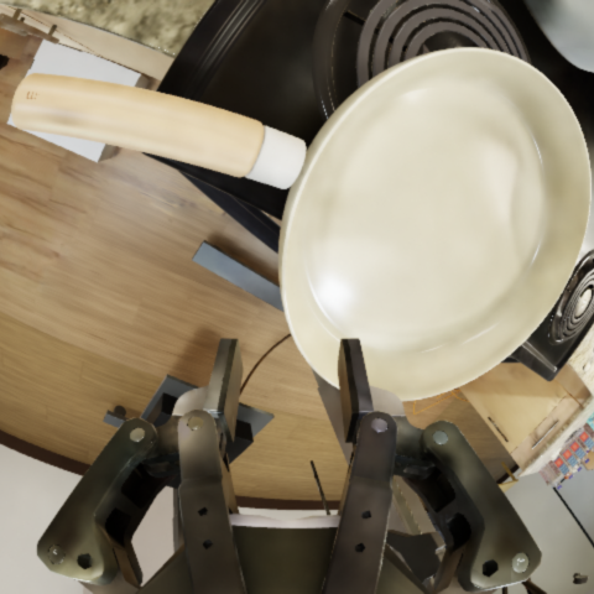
[INFO] the pan at (420, 218) distance along gripper axis: 12.0 cm.
[INFO] the pan at (420, 218) horizontal side vs hand: Right.
[INFO] the spot at pixel (309, 119) ahead of fingertips along the tool axis: 12.3 cm.
[INFO] the spot at pixel (309, 119) side-to-side offset relative to the gripper: Right: 1.1 cm.
[INFO] the spot at pixel (274, 110) or the spot at pixel (446, 137) nearest fingertips: The spot at pixel (274, 110).
